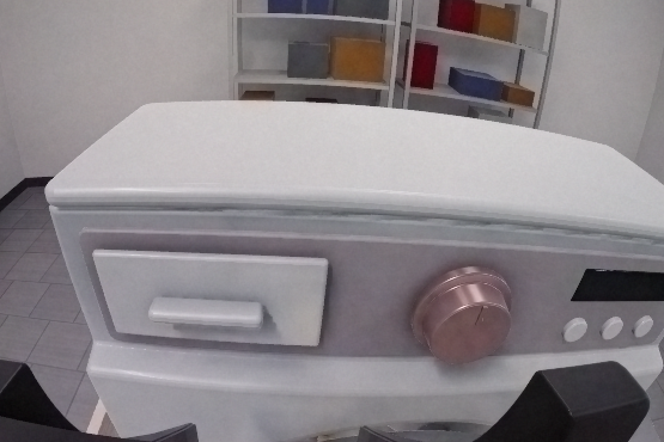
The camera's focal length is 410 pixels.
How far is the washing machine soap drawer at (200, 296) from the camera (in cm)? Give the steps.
True size ≈ 9.9 cm
Opposite edges: (104, 293), (324, 302)
Size in the image = √((324 - 104)² + (302 - 293)²) = 220 px
Depth = focal length · true size / size in the image = 410 · 9.9 / 220 = 18.4 cm
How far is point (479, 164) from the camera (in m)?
0.178
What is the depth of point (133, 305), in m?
0.179
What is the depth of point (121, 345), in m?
0.207
